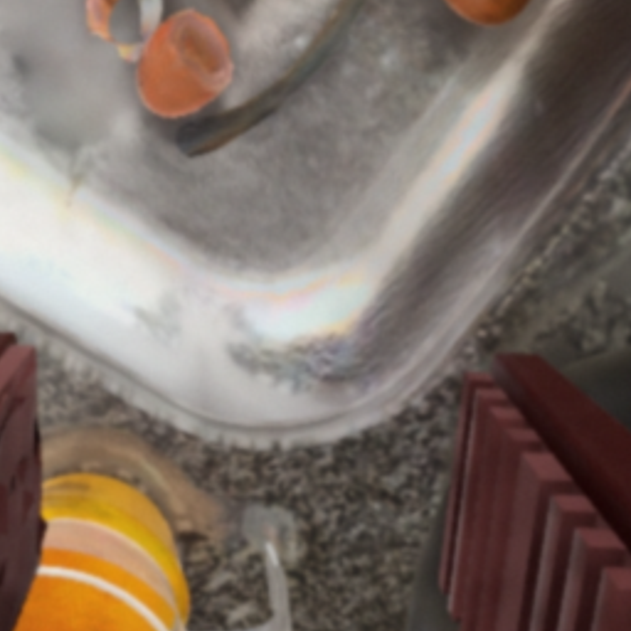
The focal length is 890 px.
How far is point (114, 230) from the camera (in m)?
0.466
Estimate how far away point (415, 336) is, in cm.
37.7
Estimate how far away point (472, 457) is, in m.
0.070
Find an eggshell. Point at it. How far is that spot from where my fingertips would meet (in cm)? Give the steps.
Where the fingertips would meet: pixel (247, 463), depth ≈ 7.9 cm
Eggshell: pixel (193, 77), depth ≈ 41.9 cm
Forward = object depth - fingertip depth = 41.9 - 7.9 = 34.0 cm
Right of the fingertips ≈ -1.2 cm
Down from the fingertips ≈ -13.3 cm
Distance = √(forward² + right² + down²) = √(34.0² + (-1.2)² + (-13.3)²) = 36.5 cm
